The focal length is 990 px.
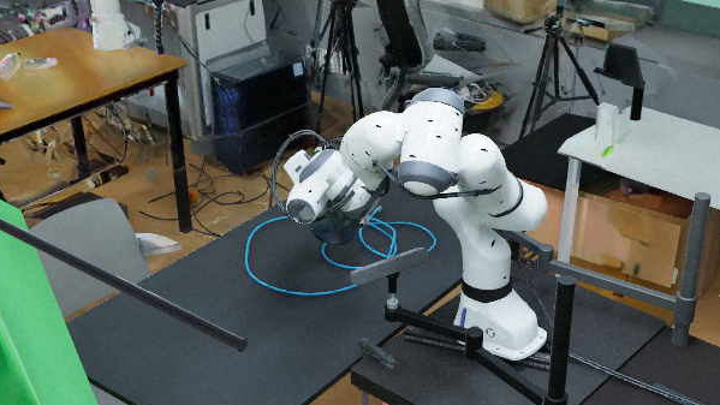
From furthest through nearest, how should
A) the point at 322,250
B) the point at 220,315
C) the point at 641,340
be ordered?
the point at 322,250
the point at 220,315
the point at 641,340

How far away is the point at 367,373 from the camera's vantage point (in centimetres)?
229.6

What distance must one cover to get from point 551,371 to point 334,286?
87.9cm

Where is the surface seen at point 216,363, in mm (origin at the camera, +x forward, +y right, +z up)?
(2371, -340, -383)

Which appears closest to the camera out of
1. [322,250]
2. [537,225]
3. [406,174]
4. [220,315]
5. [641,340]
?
[406,174]

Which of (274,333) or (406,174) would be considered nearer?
(406,174)

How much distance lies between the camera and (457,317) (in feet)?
7.79

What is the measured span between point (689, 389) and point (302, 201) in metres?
0.97

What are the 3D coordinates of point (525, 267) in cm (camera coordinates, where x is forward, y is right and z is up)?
(269.3, 45.0, -17.6)

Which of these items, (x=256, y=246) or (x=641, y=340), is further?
(x=256, y=246)

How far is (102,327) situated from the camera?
8.250 feet

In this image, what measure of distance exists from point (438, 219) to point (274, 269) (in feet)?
1.79

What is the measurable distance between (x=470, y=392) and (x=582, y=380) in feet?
0.85

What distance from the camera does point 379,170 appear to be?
6.796ft

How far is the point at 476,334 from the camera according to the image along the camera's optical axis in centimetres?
209.8

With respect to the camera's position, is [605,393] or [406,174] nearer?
[406,174]

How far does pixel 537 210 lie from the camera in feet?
7.11

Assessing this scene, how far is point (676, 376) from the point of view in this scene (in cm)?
227.8

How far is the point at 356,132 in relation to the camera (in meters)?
2.00

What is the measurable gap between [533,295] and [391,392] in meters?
0.54

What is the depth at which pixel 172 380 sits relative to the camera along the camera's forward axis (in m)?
2.32

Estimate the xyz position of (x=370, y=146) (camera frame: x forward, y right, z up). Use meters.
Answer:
(1.971, 0.022, 0.112)

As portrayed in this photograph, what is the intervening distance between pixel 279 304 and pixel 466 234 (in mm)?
608
